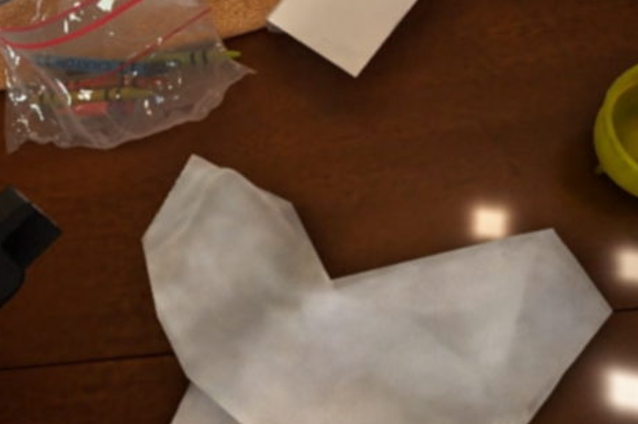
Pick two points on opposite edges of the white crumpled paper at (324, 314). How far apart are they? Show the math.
Actual size ≈ 17.3 cm
Edge pixels: (157, 314), (610, 314)
Apparent size = 610 − 157 = 453 px
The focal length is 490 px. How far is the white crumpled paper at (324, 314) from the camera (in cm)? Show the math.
Depth = focal length × actual size ÷ apparent size = 490 × 17.3 ÷ 453 = 18.7 cm
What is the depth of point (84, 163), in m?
0.27
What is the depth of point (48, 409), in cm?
22.2
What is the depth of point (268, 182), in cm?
24.5
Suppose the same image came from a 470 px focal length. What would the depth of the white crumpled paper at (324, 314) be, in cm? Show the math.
Depth = focal length × actual size ÷ apparent size = 470 × 17.3 ÷ 453 = 17.9 cm
